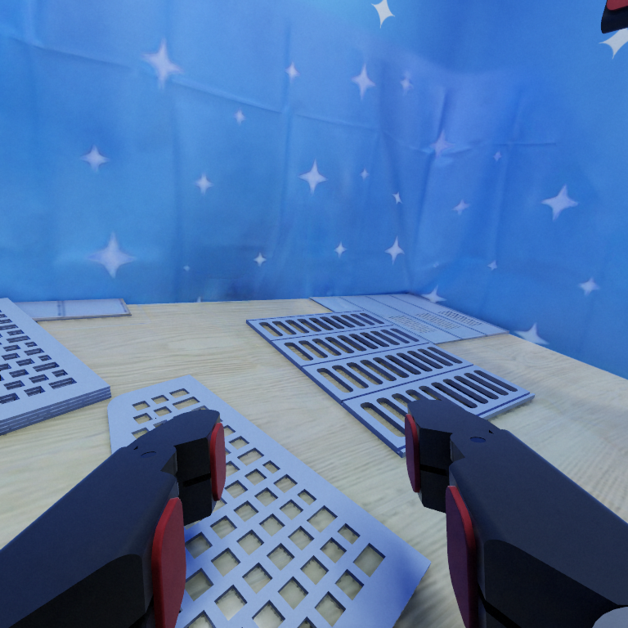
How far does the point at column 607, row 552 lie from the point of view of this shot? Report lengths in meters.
0.08 m
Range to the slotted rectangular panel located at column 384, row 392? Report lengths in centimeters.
39 cm
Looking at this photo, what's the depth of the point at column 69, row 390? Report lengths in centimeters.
30 cm
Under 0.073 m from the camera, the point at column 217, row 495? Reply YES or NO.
NO
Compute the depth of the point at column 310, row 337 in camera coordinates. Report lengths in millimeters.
520 mm
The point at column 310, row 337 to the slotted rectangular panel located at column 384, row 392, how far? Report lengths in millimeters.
162 mm
